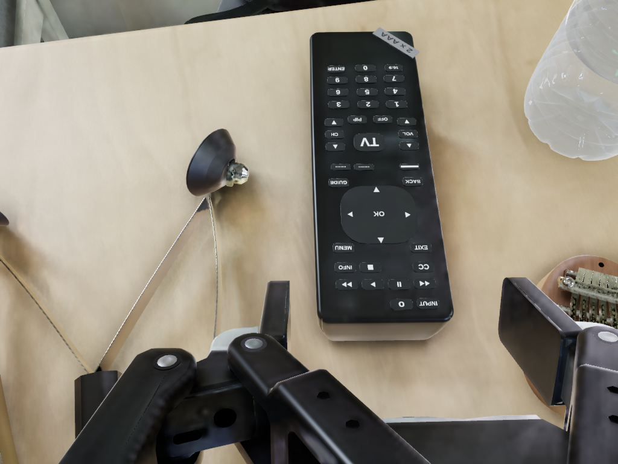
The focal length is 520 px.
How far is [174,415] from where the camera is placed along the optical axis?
0.358ft

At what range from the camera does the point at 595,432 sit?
0.082 meters

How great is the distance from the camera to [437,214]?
227mm

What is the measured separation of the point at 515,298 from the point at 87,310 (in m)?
0.181

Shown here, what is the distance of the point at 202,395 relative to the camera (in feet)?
0.363

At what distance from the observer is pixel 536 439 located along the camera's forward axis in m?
0.091

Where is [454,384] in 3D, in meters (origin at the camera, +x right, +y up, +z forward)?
(0.062, -0.065, 0.222)

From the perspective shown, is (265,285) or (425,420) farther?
(265,285)

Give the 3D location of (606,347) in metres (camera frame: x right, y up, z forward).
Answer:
(0.066, -0.025, 0.115)

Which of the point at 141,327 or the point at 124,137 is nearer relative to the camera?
the point at 141,327

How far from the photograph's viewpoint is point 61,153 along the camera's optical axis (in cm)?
27.3

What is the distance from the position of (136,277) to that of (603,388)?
200 mm

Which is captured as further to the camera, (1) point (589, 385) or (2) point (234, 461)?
(2) point (234, 461)

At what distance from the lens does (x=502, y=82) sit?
0.974 feet

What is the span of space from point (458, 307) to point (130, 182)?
17.2cm

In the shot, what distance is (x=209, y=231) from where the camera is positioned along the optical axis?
25.3 centimetres
